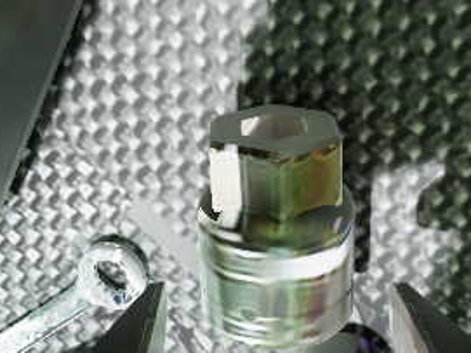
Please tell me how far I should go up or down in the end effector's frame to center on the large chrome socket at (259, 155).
2.4 centimetres up
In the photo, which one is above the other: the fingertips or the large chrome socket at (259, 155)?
the large chrome socket at (259, 155)
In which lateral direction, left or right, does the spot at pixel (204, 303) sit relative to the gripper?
left
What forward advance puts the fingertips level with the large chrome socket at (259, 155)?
~0.5 centimetres
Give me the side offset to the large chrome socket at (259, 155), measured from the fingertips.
0.3 centimetres left
